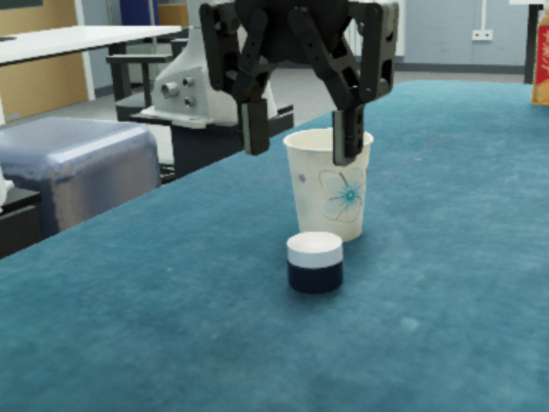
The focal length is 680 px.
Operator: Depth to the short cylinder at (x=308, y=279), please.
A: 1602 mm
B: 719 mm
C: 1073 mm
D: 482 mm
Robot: D: 482 mm
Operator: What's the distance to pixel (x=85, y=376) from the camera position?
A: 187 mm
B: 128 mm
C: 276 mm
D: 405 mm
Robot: D: 405 mm
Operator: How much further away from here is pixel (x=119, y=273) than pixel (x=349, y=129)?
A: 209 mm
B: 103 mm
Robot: B: 103 mm
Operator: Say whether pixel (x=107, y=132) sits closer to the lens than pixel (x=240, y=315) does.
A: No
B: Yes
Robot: A: No
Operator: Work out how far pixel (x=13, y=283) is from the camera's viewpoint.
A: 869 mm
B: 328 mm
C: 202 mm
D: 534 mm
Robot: D: 534 mm
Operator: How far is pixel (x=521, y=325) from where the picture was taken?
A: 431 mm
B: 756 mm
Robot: A: 431 mm
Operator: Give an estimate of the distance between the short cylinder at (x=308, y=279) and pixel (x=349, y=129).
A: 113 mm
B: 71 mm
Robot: A: 113 mm
